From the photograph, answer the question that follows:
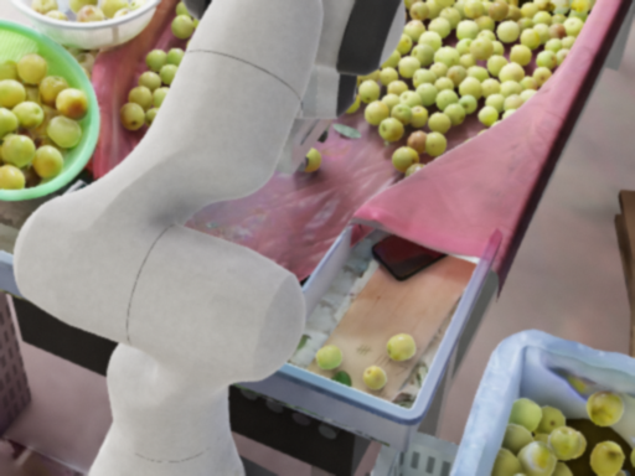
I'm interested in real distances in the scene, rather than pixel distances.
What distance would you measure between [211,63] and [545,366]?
22.81 inches

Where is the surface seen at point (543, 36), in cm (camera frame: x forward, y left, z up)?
(196.1, -35.8, 31.9)

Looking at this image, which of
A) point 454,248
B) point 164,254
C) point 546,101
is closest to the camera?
point 164,254

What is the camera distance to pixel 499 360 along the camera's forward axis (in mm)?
1386

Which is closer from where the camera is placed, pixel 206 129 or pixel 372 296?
pixel 206 129

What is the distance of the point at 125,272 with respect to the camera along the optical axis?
3.259ft

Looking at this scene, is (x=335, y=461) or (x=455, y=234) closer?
(x=455, y=234)

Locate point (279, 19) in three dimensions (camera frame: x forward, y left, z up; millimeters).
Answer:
(1046, 32, 185)

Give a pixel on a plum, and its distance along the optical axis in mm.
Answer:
[404, 161], 1795 mm

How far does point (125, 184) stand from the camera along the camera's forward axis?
1015 millimetres

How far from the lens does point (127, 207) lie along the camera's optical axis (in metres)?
1.01

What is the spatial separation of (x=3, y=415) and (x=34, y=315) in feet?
1.67

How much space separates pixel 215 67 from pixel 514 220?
27.54 inches

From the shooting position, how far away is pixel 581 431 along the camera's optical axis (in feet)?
4.68

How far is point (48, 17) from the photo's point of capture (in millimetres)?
1769

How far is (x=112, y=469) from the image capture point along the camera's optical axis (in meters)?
1.19

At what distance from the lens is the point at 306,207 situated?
1785mm

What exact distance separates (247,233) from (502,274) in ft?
1.22
